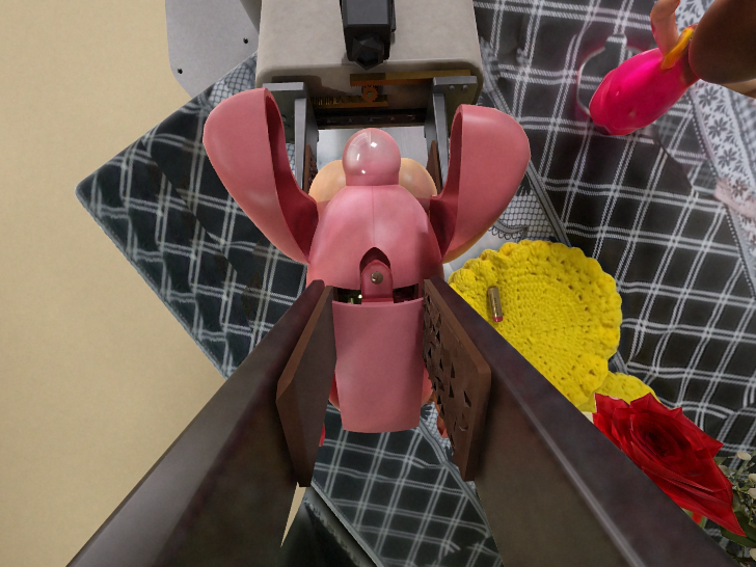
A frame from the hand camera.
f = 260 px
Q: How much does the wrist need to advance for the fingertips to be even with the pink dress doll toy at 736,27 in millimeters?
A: 170 mm
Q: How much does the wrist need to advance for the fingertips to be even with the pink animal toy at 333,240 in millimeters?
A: 13 mm
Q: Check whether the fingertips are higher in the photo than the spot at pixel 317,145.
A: No
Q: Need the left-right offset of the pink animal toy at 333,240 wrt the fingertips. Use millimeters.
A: Left by 15 mm
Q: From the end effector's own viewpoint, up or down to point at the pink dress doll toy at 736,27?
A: Up
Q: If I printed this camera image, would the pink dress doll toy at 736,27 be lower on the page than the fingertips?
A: No
